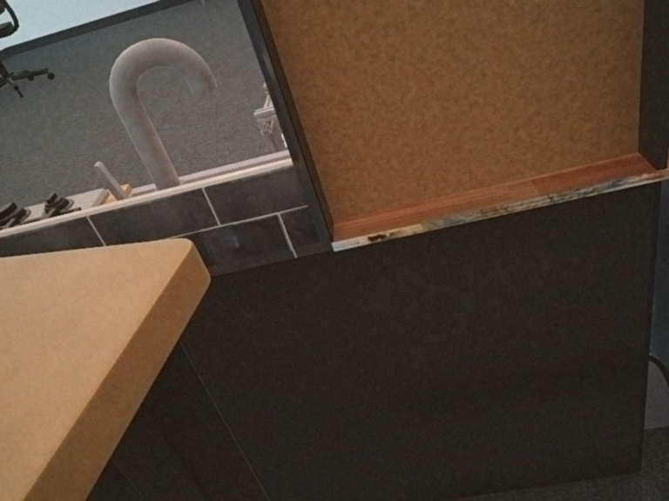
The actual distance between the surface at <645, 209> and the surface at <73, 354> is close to 21.4 inches.
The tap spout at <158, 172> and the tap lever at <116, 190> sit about 2.4 inches from each other.
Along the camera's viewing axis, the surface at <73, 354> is 8.5 inches out.
